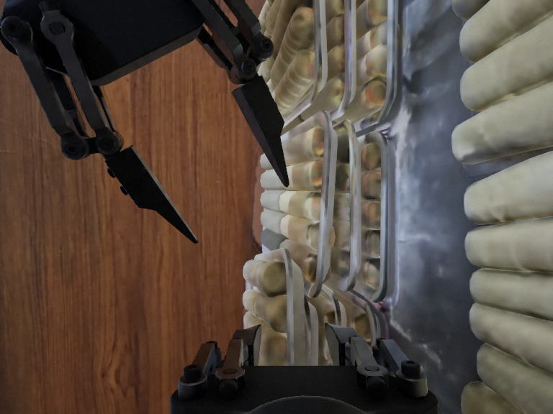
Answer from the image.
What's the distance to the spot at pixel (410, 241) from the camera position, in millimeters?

~254 mm.

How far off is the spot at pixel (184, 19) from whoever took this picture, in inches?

~5.6 in.

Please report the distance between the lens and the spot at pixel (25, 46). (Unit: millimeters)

~123 mm.

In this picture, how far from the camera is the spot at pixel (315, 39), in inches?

~9.2 in.

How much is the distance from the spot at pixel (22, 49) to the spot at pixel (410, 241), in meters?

~0.253 m.

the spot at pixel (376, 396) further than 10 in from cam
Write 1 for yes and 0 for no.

0

